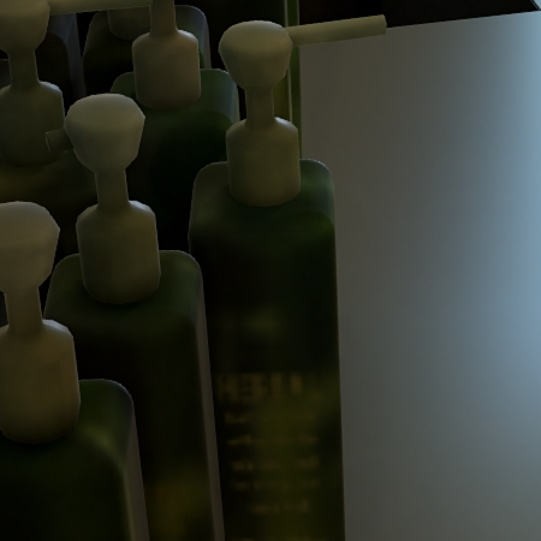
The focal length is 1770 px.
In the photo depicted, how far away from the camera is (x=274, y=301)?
0.58 meters

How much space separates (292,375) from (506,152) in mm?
406

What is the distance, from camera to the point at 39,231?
450 millimetres

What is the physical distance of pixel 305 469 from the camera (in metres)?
0.62

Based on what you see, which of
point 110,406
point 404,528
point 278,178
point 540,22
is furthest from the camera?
point 540,22

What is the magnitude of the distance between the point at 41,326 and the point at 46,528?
55 mm

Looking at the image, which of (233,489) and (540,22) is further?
(540,22)

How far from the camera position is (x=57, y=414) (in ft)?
1.56

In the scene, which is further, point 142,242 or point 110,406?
point 142,242

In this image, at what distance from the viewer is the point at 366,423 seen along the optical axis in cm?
77.6

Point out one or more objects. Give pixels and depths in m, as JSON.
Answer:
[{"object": "green pump bottle", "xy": [16, 464], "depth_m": 0.473}]

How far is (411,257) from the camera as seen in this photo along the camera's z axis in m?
0.89

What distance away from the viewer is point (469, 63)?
106.8cm

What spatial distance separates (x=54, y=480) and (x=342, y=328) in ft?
1.24

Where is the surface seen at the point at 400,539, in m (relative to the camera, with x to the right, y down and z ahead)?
(0.053, 0.109, 0.713)

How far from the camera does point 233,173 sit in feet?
1.89

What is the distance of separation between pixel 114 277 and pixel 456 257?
1.262 ft

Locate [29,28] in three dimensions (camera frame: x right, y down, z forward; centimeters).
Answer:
(-7.9, -7.9, 58.1)
